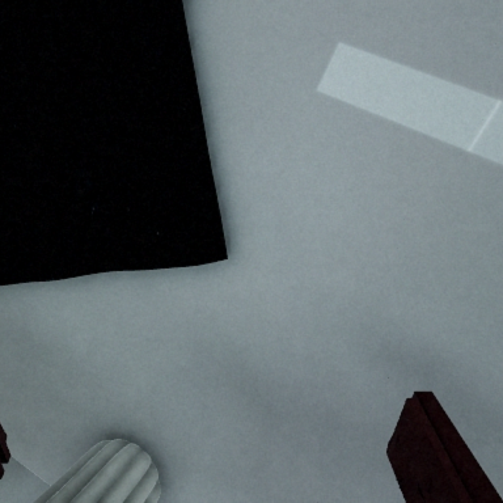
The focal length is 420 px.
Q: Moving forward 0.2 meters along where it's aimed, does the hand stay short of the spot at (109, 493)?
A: no
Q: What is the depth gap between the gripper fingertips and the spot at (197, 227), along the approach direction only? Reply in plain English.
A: 0.130 meters more.
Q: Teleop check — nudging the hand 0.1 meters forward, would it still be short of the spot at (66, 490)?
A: no
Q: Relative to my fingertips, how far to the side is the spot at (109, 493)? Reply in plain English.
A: My estimate is 0.050 meters to the left.
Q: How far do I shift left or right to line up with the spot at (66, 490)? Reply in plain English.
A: Close to 0.072 meters to the left.
